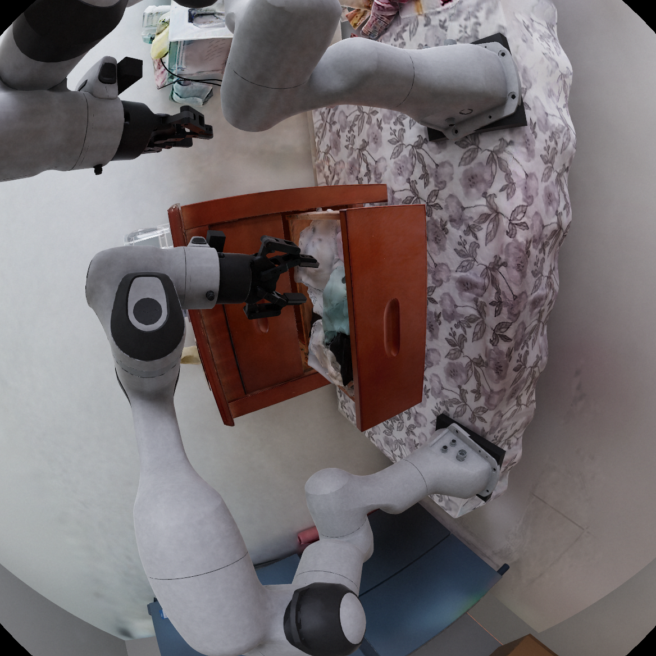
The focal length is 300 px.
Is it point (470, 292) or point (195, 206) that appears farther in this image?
point (470, 292)

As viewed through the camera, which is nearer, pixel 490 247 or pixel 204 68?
pixel 490 247

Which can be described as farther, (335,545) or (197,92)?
(197,92)

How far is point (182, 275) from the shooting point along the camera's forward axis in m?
0.347

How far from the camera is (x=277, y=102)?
1.011ft

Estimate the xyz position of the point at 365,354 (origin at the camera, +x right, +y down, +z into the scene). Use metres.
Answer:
(0.059, 0.042, 0.474)

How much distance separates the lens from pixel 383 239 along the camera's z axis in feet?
1.385

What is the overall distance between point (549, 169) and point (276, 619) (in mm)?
759

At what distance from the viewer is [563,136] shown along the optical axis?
36.6 centimetres

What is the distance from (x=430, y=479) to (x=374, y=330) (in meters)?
0.384

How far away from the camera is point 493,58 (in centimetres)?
28.2

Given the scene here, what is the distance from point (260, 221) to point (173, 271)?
10.89 inches

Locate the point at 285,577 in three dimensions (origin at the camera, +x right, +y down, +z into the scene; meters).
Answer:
(-0.235, 1.352, 1.247)

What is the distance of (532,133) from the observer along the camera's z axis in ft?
1.148

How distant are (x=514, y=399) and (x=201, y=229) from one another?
2.498ft

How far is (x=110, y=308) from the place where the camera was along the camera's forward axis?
0.278 meters

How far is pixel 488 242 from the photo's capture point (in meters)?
0.482
